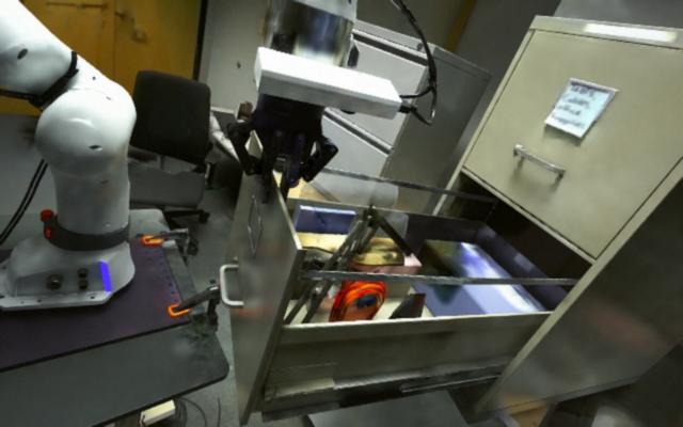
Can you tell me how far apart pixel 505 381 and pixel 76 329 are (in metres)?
0.821

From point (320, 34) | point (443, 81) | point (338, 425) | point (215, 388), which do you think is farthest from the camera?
point (215, 388)

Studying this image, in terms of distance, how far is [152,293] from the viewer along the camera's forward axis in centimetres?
74.2

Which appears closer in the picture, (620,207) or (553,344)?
(620,207)

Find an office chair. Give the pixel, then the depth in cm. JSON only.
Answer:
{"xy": [179, 137], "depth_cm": 200.5}

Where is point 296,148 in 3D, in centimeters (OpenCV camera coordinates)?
(-5.3, -7.6, 39.0)

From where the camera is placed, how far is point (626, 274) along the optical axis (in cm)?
56.4

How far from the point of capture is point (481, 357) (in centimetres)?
61.7

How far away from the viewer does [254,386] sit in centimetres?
40.8

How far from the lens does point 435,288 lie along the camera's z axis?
0.758 meters

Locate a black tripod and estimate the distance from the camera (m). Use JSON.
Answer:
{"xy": [374, 221], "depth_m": 0.680}

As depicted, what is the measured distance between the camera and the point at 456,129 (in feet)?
4.576

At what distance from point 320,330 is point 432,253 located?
0.443 metres

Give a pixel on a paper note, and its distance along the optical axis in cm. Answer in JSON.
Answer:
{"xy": [584, 113], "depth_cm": 56.5}

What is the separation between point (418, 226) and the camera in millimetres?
847

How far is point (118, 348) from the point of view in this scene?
2.058 ft

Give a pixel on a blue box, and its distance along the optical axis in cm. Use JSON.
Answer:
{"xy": [305, 223], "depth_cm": 67.9}

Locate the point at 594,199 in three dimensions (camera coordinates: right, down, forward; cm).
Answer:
(41.2, -2.3, 54.0)

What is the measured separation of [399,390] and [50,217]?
71.3cm

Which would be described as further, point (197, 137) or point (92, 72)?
point (197, 137)

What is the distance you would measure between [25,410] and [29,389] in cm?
3.5
